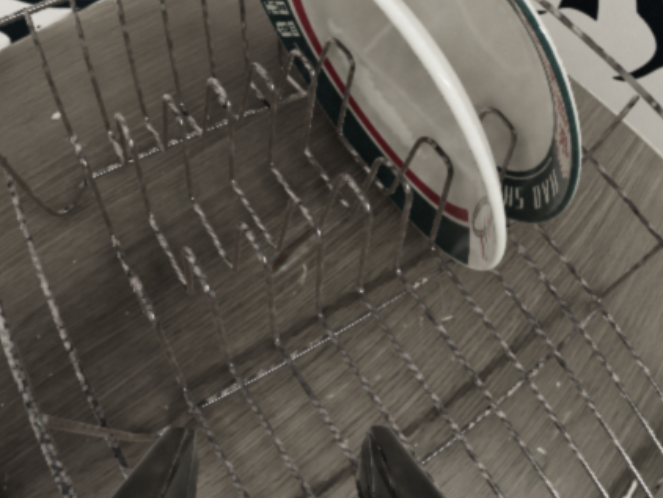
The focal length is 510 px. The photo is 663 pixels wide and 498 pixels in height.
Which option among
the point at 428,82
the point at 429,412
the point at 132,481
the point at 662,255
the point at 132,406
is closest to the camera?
the point at 132,481

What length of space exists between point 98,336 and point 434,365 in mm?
187

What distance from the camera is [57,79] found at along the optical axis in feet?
1.102

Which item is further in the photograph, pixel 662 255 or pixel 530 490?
pixel 662 255

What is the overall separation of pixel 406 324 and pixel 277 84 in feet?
0.656

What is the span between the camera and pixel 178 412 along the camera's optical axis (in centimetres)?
24.5

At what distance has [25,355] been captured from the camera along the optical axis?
24.1 cm

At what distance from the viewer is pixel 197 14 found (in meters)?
0.392

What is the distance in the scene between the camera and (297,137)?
13.46 inches

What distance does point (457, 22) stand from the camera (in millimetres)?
237

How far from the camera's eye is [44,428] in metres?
0.128

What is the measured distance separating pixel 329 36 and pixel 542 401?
23.4cm

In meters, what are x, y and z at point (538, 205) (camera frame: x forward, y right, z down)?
(0.258, 0.111, -0.022)

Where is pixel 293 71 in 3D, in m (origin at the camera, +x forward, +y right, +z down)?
(0.373, -0.028, -0.136)

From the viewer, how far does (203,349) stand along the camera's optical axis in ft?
0.863

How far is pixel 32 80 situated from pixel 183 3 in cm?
15.0

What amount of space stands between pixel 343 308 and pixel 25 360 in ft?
0.594

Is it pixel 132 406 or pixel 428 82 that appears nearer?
pixel 428 82

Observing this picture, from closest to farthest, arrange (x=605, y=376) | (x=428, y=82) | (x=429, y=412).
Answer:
(x=428, y=82)
(x=429, y=412)
(x=605, y=376)

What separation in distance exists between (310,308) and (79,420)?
0.140 metres

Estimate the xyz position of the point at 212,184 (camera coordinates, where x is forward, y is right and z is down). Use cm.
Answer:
(31.3, -7.5, -4.0)

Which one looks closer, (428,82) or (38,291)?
(428,82)

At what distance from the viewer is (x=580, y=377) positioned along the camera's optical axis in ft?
0.948
